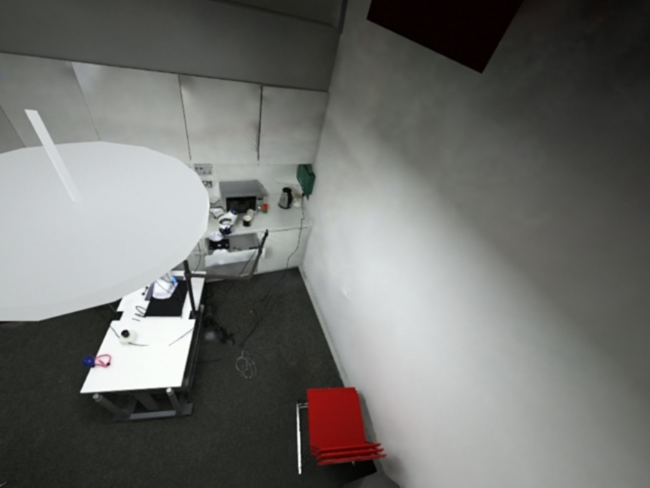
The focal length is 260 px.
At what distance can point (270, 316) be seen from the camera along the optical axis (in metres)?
3.183

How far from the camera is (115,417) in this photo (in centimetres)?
218.5

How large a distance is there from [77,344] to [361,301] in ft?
9.037

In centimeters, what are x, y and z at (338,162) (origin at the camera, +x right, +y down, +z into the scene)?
(13.0, -73.4, 235.5)

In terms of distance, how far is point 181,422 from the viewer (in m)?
2.328

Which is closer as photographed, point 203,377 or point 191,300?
point 191,300

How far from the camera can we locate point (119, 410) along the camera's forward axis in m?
2.044

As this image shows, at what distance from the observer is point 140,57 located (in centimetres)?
173.4

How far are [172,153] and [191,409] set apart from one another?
2.281m

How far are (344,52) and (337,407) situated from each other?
2.877 meters

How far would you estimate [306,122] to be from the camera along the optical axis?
96.87 inches

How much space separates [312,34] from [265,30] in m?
0.365

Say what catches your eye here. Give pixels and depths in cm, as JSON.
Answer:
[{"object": "microwave", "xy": [234, 190], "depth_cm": 283.3}, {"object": "cupboard door", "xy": [208, 106], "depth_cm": 206.8}]

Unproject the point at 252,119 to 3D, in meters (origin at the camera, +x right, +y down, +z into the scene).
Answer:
(-0.621, -1.085, 2.269)

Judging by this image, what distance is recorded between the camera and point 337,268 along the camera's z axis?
2.659m

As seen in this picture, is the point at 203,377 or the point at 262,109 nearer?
the point at 262,109

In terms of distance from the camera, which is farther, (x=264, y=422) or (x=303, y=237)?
(x=303, y=237)

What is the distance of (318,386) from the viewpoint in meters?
2.779
